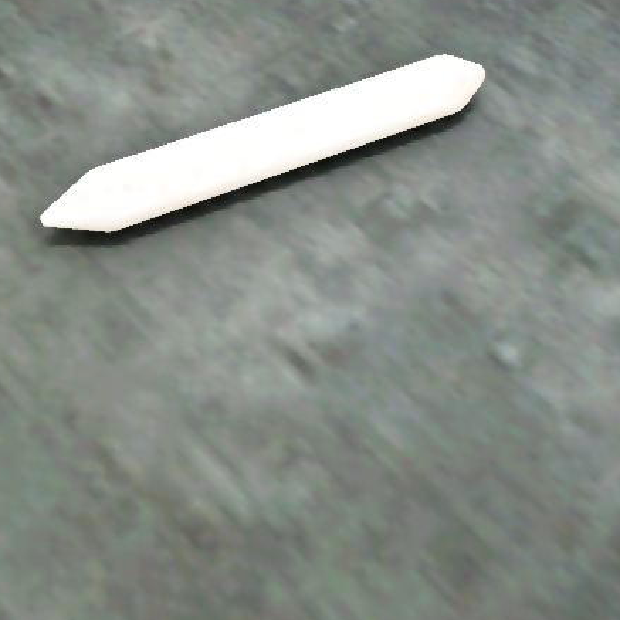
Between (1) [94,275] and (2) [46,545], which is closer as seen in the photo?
(2) [46,545]

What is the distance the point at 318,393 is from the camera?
0.213m

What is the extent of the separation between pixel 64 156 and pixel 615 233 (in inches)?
4.30

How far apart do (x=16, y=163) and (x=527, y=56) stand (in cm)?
11.3

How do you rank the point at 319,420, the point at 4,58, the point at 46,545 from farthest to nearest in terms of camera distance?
the point at 4,58, the point at 319,420, the point at 46,545

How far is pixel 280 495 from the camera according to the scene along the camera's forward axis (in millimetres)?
200

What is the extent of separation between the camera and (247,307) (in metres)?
0.222

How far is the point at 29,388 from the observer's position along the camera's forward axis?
20.6 cm

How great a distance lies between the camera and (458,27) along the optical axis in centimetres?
27.2

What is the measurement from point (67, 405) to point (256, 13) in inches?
4.24

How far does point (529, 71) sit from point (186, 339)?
103 mm

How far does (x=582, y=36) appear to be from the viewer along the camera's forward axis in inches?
10.81

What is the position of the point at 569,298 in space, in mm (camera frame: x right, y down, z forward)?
(48, -2, 231)

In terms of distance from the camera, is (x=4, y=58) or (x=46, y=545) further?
(x=4, y=58)

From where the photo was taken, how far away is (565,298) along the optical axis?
231 millimetres

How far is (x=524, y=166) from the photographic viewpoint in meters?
0.249

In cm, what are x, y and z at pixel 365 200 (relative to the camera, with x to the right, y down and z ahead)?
(1.1, -2.1, 24.0)
